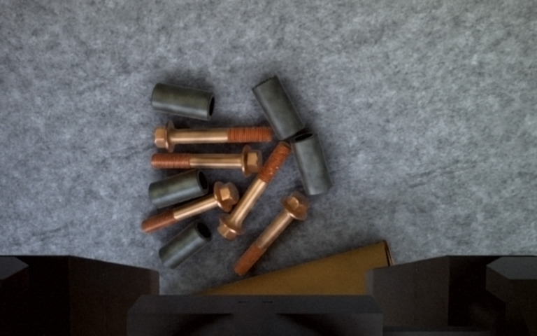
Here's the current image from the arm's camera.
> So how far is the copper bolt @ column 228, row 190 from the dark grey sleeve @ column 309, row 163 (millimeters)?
The straight-line distance between the copper bolt @ column 228, row 190 and the dark grey sleeve @ column 309, row 163 is 55mm.
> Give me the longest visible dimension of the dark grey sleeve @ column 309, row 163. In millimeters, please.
The longest side of the dark grey sleeve @ column 309, row 163 is approximately 39mm.
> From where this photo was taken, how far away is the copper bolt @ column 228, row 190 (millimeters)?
Along the camera's viewing axis, the copper bolt @ column 228, row 190 is 293mm out.
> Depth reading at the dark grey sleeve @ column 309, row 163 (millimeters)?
The scene depth at the dark grey sleeve @ column 309, row 163 is 279mm.
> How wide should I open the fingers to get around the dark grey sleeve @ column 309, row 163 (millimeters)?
Side to side, the width of the dark grey sleeve @ column 309, row 163 is about 18mm.
